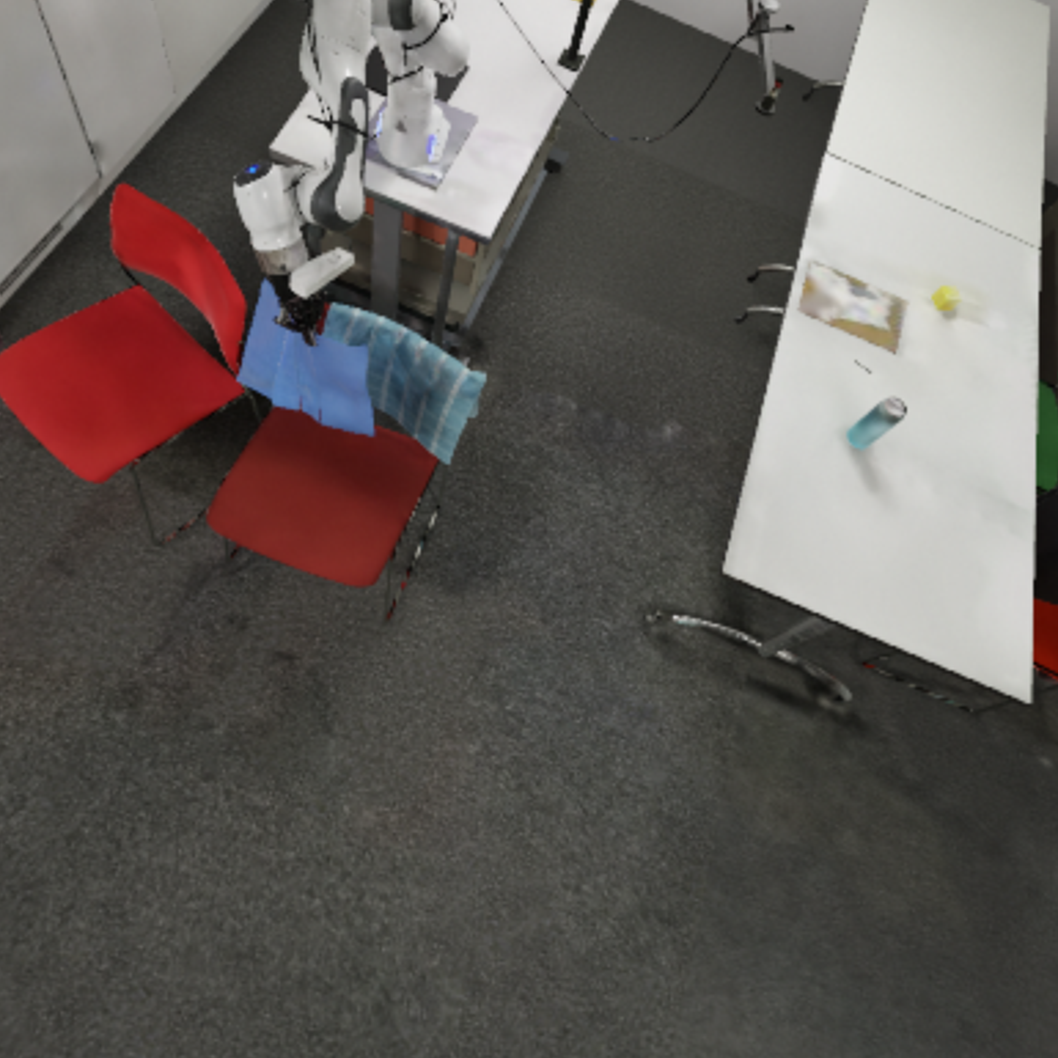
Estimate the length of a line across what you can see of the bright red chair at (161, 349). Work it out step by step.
Physical size ~ 60.3 cm
Edges: (73, 472), (225, 261)
Size in the image = sqrt((225 - 73)**2 + (472 - 261)**2) = 260 px
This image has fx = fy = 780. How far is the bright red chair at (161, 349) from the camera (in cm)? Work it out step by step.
Distance = focal length * physical size / size in the image = 780 * 60.3 / 260 = 180.9 cm
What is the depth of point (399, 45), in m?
1.731
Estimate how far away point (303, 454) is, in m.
1.946
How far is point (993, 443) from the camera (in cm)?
207.1
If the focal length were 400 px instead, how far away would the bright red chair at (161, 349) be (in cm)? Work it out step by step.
Distance = focal length * physical size / size in the image = 400 * 60.3 / 260 = 92.8 cm
